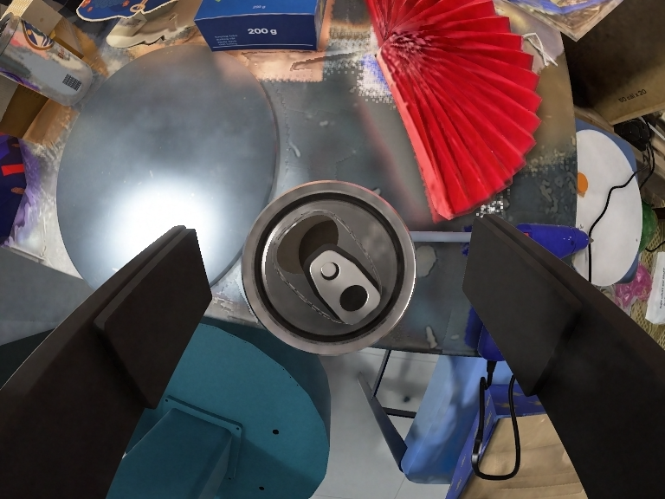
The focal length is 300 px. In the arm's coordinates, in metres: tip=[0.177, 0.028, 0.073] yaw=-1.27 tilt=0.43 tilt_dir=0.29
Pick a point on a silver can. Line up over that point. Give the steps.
Silver can: at (318, 271)
Spot straight below the gripper: (335, 258)
Error right in the image: about -0.005 m
Error up in the image: about -0.003 m
Image right, in the arm's axes = (cos(yaw), sin(yaw)) = (cos(-1.27), sin(-1.27)) = (0.296, -0.955)
Image up, in the arm's axes = (-sin(yaw), cos(yaw)) = (0.955, 0.296)
Move = error right * image right + error up * image up = -0.005 * (0.296, -0.955) + (-0.003) * (0.955, 0.296) = (-0.004, 0.004) m
New position = tip + move = (0.177, 0.028) + (-0.004, 0.004) = (0.173, 0.032) m
Length of the move = sqrt((-0.004)^2 + 0.004^2) = 0.006 m
Lined up before moving (within 0.02 m)? 0.006 < 0.02, so yes
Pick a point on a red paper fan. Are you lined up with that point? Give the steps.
Red paper fan: at (459, 148)
Spot straight below the gripper: (335, 258)
Error right in the image: about 0.097 m
Error up in the image: about 0.073 m
Image right, in the arm's axes = (cos(yaw), sin(yaw)) = (cos(-1.27), sin(-1.27)) = (0.296, -0.955)
Image up, in the arm's axes = (-sin(yaw), cos(yaw)) = (0.955, 0.296)
Move = error right * image right + error up * image up = 0.097 * (0.296, -0.955) + 0.073 * (0.955, 0.296) = (0.098, -0.071) m
New position = tip + move = (0.177, 0.028) + (0.098, -0.071) = (0.275, -0.043) m
Length of the move = sqrt(0.098^2 + (-0.071)^2) = 0.121 m
Lined up (within 0.02 m)? 0.121 >= 0.02, so no
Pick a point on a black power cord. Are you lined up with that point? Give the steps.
Black power cord: at (474, 463)
Spot straight below the gripper: (335, 258)
Error right in the image: about 0.097 m
Error up in the image: about -0.158 m
Image right, in the arm's axes = (cos(yaw), sin(yaw)) = (cos(-1.27), sin(-1.27)) = (0.296, -0.955)
Image up, in the arm's axes = (-sin(yaw), cos(yaw)) = (0.955, 0.296)
Move = error right * image right + error up * image up = 0.097 * (0.296, -0.955) + (-0.158) * (0.955, 0.296) = (-0.122, -0.139) m
New position = tip + move = (0.177, 0.028) + (-0.122, -0.139) = (0.055, -0.111) m
Length of the move = sqrt((-0.122)^2 + (-0.139)^2) = 0.185 m
Lined up (within 0.02 m)? 0.185 >= 0.02, so no
